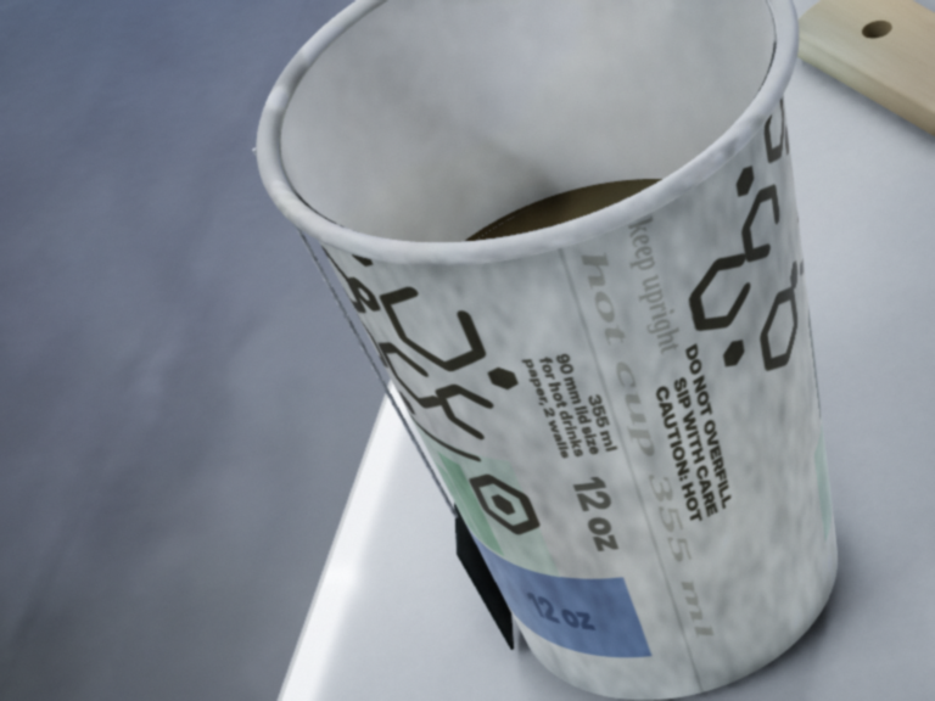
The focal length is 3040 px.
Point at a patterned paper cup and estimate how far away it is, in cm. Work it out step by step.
Pixel: (563, 273)
Edge pixels: (367, 360), (811, 327)
Size in pixels = sqrt((811 - 367)^2 + (360 - 327)^2) = 445 px
True size: about 7.4 cm
Distance from the camera = focal length * true size / size in pixels = 3040 * 7.4 / 445 = 50.6 cm
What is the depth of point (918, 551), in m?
0.549
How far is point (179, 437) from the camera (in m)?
2.047
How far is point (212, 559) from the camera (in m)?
1.940
